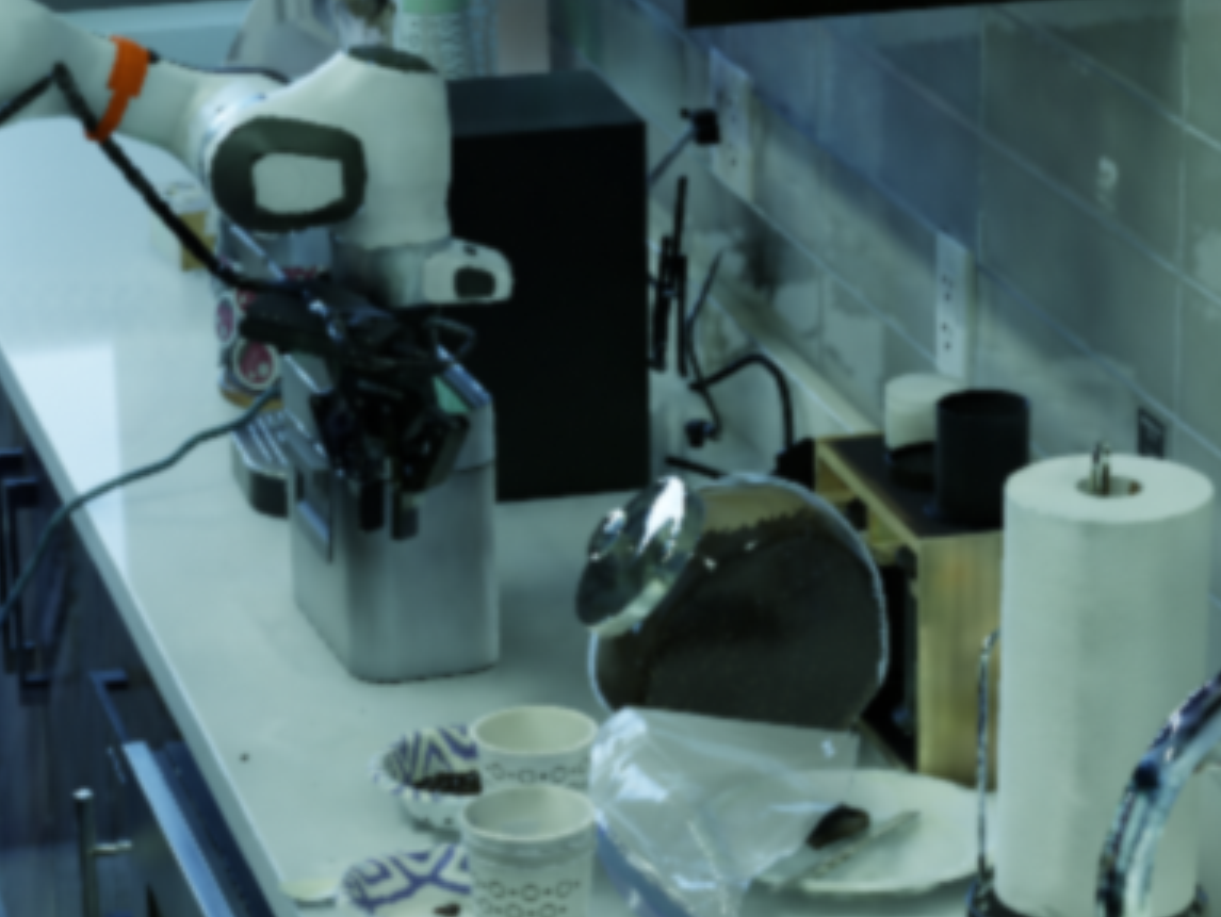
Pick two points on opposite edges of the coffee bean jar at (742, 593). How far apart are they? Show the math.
Physical size ≈ 18.8 cm
Opposite edges: (733, 718), (752, 473)
Apparent size = √((752 − 733)² + (718 − 473)²) = 246 px
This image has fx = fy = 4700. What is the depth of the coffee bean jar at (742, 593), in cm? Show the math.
Depth = focal length × physical size / apparent size = 4700 × 18.8 / 246 = 359.2 cm
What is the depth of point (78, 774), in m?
4.39
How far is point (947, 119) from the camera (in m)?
3.62
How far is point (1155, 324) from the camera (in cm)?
323.9
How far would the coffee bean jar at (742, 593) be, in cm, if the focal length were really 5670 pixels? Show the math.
Depth = focal length × physical size / apparent size = 5670 × 18.8 / 246 = 433.3 cm
